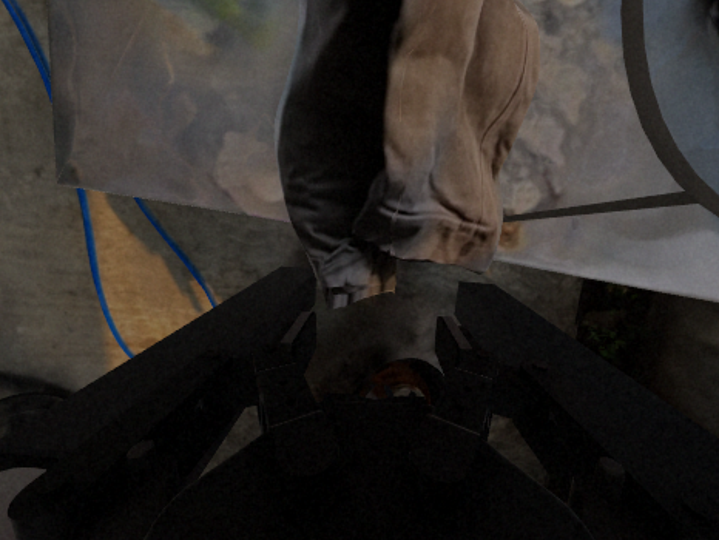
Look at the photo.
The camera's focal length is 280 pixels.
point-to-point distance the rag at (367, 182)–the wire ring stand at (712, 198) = 4.8 in.
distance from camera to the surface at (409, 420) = 3.0 in.
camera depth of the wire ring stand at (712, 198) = 3.3 in.
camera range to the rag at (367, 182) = 5.3 in.
